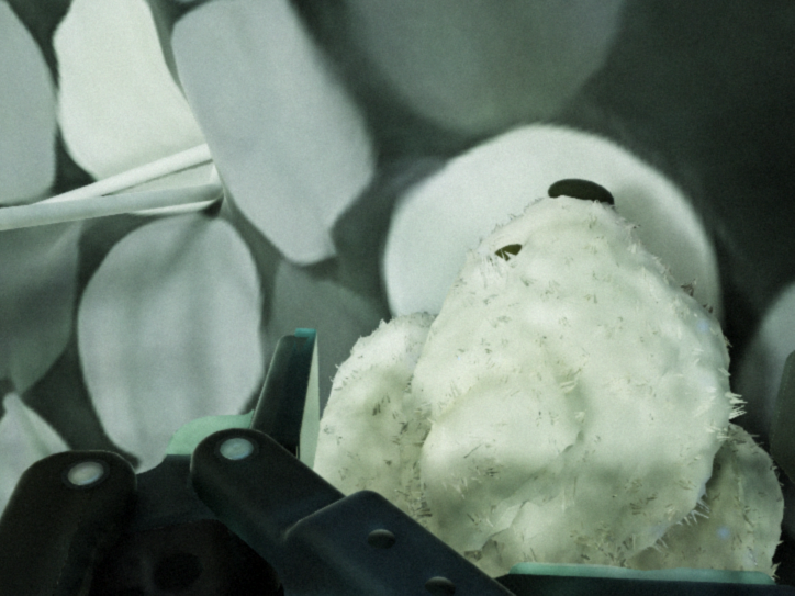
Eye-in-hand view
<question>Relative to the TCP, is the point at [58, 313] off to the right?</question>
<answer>no</answer>
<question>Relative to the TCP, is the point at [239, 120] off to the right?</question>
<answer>no</answer>
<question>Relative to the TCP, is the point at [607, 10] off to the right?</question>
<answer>yes</answer>
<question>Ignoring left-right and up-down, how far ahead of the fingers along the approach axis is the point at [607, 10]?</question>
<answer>about 0.047 metres</answer>
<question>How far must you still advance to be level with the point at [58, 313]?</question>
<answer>about 0.156 metres</answer>
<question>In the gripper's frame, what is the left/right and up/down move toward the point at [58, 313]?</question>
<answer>left by 0.161 metres, down by 0.062 metres</answer>
